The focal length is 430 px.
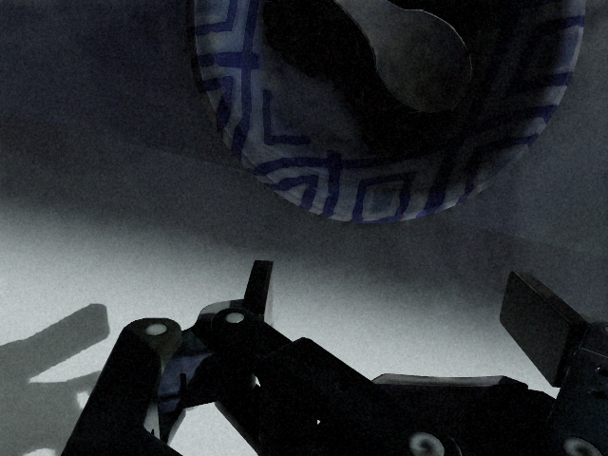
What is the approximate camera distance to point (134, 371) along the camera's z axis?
0.292 feet

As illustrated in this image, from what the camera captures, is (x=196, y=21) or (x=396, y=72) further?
(x=396, y=72)

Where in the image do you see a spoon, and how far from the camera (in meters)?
(412,43), 0.186 meters

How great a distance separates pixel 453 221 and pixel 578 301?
8.8cm

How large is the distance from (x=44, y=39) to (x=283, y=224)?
0.138 m

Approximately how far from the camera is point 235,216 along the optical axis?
0.220 meters

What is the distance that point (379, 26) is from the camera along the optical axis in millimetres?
173

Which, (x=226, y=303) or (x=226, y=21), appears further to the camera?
(x=226, y=21)

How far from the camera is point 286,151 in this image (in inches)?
7.23

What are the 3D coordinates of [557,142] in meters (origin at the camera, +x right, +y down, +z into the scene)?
(0.125, -0.042, 0.211)

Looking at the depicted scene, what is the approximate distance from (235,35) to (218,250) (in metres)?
0.105

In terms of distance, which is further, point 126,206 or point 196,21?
point 126,206

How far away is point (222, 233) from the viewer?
8.76 inches

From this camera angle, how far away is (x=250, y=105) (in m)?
0.178

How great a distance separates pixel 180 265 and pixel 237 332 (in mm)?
133

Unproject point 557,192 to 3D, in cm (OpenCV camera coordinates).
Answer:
(12.9, -1.8, 21.9)

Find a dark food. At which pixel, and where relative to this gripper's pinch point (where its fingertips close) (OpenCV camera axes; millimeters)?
(275, 11), offset (-43, -111, 13)

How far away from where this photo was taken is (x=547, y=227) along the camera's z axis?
224 millimetres

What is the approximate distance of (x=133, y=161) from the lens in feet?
0.691
